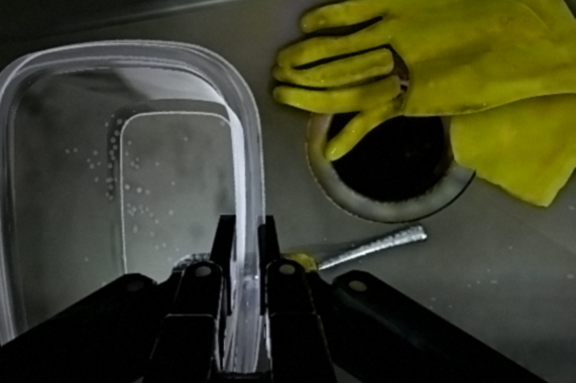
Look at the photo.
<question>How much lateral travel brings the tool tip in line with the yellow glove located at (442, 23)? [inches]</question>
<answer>right 4.8 inches</answer>
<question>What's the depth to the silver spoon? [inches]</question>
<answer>9.9 inches</answer>
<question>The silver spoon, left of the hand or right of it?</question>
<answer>right</answer>
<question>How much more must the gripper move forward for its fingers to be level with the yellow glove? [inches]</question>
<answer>4.4 inches</answer>
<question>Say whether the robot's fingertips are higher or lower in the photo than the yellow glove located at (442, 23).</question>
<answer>lower</answer>
